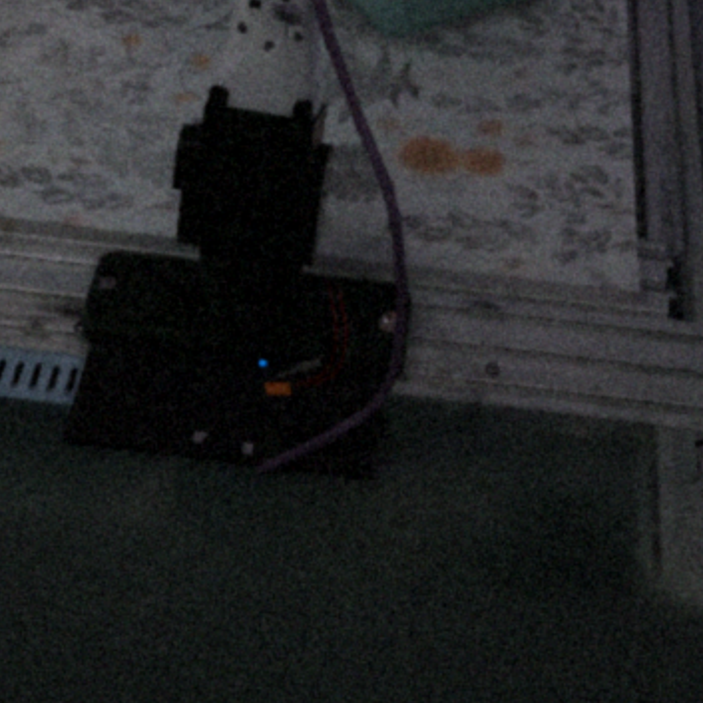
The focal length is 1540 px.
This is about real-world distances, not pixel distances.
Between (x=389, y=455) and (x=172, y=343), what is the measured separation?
0.497 ft

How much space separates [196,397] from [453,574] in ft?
0.62

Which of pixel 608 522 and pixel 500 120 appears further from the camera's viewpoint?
pixel 500 120

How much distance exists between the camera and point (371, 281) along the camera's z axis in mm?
1035

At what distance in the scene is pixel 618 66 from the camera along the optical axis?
1.17 meters

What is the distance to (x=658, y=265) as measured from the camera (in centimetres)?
105.3

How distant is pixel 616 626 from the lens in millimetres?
844

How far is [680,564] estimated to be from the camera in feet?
2.86

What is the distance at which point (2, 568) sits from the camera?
2.764 feet

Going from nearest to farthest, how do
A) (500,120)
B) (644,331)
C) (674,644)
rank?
(674,644)
(644,331)
(500,120)

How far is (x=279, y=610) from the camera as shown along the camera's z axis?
0.84 metres

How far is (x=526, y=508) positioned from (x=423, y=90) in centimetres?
38.1

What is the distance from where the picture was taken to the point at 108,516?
869 millimetres

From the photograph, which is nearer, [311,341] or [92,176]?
[311,341]

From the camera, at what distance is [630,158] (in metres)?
1.10

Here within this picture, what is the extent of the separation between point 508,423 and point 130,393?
0.748ft

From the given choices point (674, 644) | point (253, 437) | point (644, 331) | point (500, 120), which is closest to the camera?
point (674, 644)

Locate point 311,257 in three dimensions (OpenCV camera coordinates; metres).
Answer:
(-0.023, -0.055, 0.896)

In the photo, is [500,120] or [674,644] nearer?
[674,644]

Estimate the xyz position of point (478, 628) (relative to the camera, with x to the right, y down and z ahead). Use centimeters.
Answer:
(6.8, 14.8, 83.7)

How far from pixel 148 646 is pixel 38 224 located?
1.096 feet

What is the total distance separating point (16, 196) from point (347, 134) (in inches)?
9.39

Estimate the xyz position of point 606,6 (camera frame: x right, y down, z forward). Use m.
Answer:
(0.205, -0.277, 1.224)
